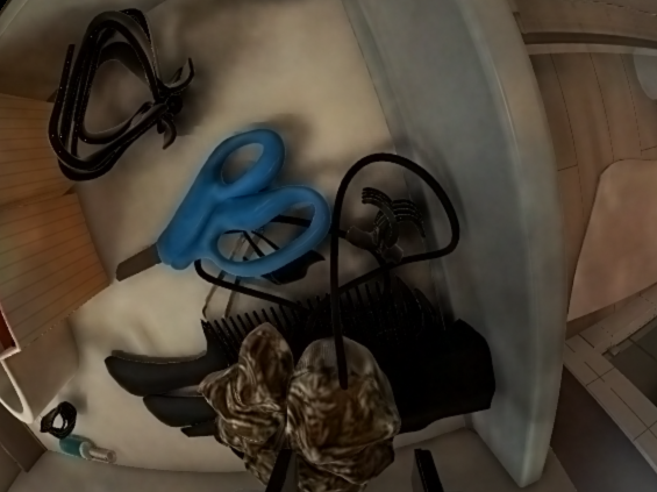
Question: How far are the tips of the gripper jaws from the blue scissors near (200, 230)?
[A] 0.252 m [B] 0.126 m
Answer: [B] 0.126 m

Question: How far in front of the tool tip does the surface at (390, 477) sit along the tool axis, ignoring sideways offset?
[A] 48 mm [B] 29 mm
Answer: [A] 48 mm

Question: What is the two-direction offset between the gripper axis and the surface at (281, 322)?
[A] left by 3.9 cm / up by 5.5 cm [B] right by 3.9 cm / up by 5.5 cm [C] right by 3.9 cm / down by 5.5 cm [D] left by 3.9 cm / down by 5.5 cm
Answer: [A] left by 3.9 cm / up by 5.5 cm

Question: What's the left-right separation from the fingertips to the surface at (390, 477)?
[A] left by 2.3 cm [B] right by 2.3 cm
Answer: [B] right by 2.3 cm

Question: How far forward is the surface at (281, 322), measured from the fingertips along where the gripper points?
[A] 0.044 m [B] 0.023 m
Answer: [A] 0.044 m

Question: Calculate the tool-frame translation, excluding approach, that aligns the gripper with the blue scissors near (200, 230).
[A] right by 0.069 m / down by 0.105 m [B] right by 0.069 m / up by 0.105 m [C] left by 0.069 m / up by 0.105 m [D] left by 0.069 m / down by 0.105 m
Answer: [C] left by 0.069 m / up by 0.105 m

